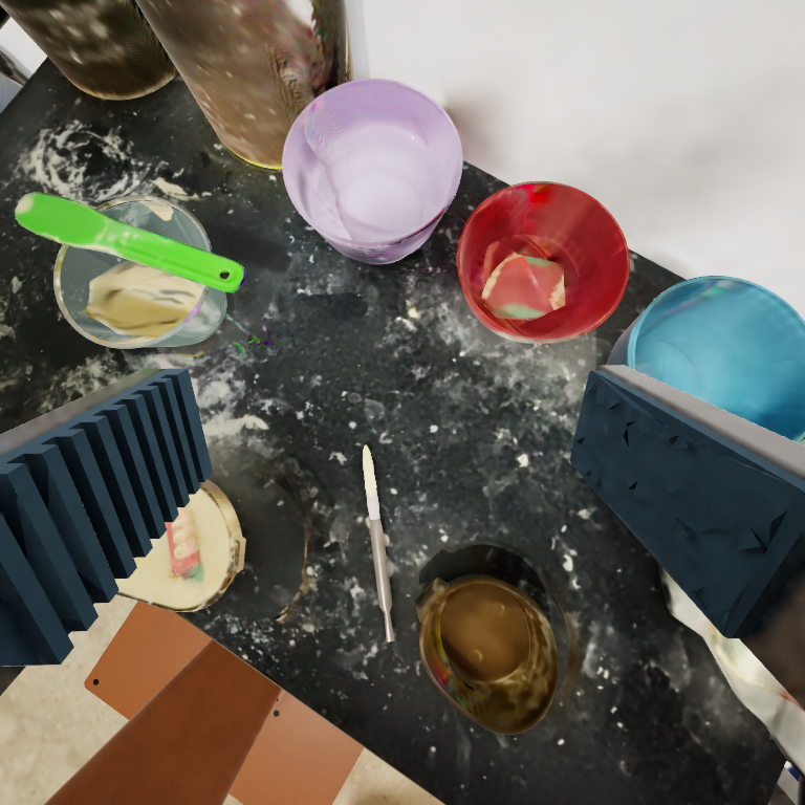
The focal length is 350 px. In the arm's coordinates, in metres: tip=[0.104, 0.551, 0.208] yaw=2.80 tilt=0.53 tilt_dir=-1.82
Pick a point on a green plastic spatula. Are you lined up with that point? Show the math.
Green plastic spatula: pixel (35, 210)
Spot straight below the gripper: (401, 439)
Offset right in the image ≈ -0.224 m
Offset up in the image ≈ 0.143 m
Image right, in the arm's axes = (cos(yaw), sin(yaw)) = (cos(2.80), sin(2.80)) = (-0.942, 0.335)
Image up, in the arm's axes = (-sin(yaw), cos(yaw)) = (-0.335, -0.942)
Move = offset right · image right + offset up · image up = -0.224 · (-0.942, 0.335) + 0.143 · (-0.335, -0.942) = (0.163, -0.210) m
Target = tip + move = (0.104, 0.551) + (0.163, -0.210) = (0.267, 0.341) m
Distance to move = √(0.163² + (-0.210)²) = 0.266 m
Lined up (within 0.02 m)? 0.266 ≥ 0.02, so no
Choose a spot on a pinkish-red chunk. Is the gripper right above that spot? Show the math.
Pinkish-red chunk: pixel (538, 295)
Spot straight below the gripper: (401, 439)
Offset right in the image ≈ 0.093 m
Offset up in the image ≈ 0.096 m
Image right, in the arm's axes = (cos(yaw), sin(yaw)) = (cos(2.80), sin(2.80)) = (-0.942, 0.335)
Image up, in the arm's axes = (-sin(yaw), cos(yaw)) = (-0.335, -0.942)
Move = offset right · image right + offset up · image up = 0.093 · (-0.942, 0.335) + 0.096 · (-0.335, -0.942) = (-0.120, -0.059) m
Target = tip + move = (0.104, 0.551) + (-0.120, -0.059) = (-0.016, 0.492) m
Distance to move = √((-0.120)² + (-0.059)²) = 0.134 m
Lined up (within 0.02 m)? 0.134 ≥ 0.02, so no
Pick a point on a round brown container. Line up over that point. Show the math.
Round brown container: pixel (499, 652)
Spot straight below the gripper: (401, 439)
Offset right in the image ≈ 0.064 m
Offset up in the image ≈ -0.142 m
Image right, in the arm's axes = (cos(yaw), sin(yaw)) = (cos(2.80), sin(2.80)) = (-0.942, 0.335)
Image up, in the arm's axes = (-sin(yaw), cos(yaw)) = (-0.335, -0.942)
Move = offset right · image right + offset up · image up = 0.064 · (-0.942, 0.335) + (-0.142) · (-0.335, -0.942) = (-0.013, 0.155) m
Target = tip + move = (0.104, 0.551) + (-0.013, 0.155) = (0.091, 0.706) m
Distance to move = √((-0.013)² + 0.155²) = 0.156 m
Lined up before moving (within 0.02 m)? 0.156 ≥ 0.02, so no
